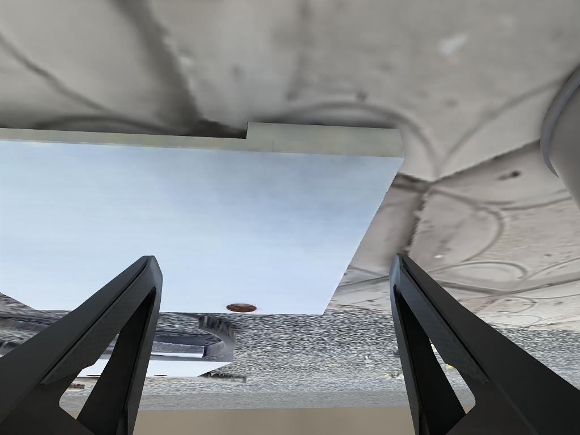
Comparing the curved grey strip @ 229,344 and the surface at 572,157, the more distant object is the curved grey strip @ 229,344.
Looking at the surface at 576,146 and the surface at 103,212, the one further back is the surface at 103,212.
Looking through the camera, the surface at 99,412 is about 0.103 metres away.
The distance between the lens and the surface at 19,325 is 0.424 metres.
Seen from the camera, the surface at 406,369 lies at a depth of 0.113 metres.
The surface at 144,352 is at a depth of 0.113 metres.
